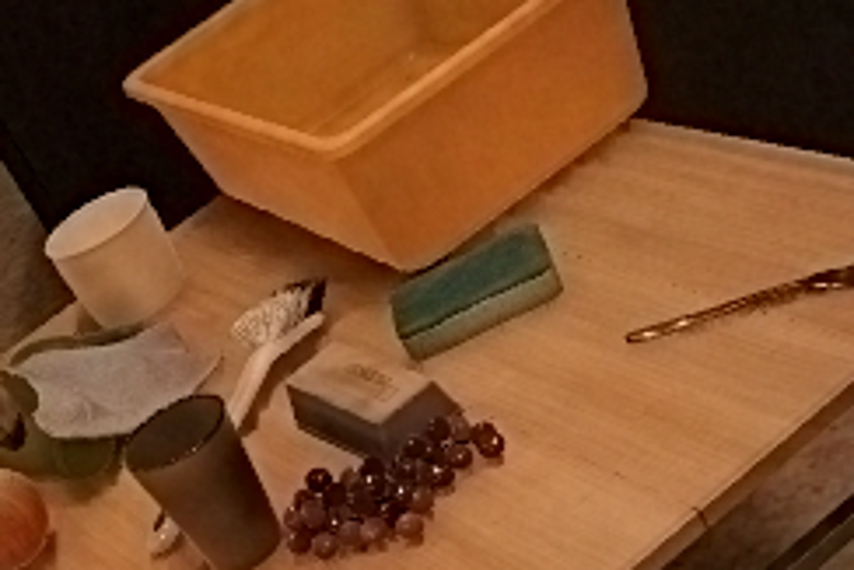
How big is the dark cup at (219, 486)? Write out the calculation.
Real size ≈ 11.6 cm
Edges: (155, 412), (276, 551)
Apparent size = sqrt((276 - 155)^2 + (551 - 412)^2) = 184 px
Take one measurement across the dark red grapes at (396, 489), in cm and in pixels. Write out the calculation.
Real size ≈ 14.4 cm
Edges: (287, 536), (503, 443)
Apparent size = sqrt((503 - 287)^2 + (536 - 443)^2) = 235 px
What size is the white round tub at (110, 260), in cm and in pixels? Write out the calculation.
Real size ≈ 9.0 cm
Edges: (70, 286), (167, 233)
Apparent size = sqrt((167 - 70)^2 + (286 - 233)^2) = 111 px
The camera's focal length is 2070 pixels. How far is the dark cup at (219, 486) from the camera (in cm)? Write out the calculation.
Depth = focal length * real size / apparent size = 2070 * 11.6 / 184 = 130.5 cm
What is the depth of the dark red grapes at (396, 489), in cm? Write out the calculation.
Depth = focal length * real size / apparent size = 2070 * 14.4 / 235 = 126.8 cm
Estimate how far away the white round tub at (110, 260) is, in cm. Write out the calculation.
Depth = focal length * real size / apparent size = 2070 * 9.0 / 111 = 167.8 cm
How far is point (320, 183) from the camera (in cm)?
151.6
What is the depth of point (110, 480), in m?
1.488
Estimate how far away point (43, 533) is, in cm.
143.8
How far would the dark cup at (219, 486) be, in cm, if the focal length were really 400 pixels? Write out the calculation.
Depth = focal length * real size / apparent size = 400 * 11.6 / 184 = 25.2 cm
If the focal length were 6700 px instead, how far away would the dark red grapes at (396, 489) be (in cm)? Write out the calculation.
Depth = focal length * real size / apparent size = 6700 * 14.4 / 235 = 410.6 cm
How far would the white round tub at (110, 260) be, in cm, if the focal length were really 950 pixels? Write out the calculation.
Depth = focal length * real size / apparent size = 950 * 9.0 / 111 = 77.0 cm
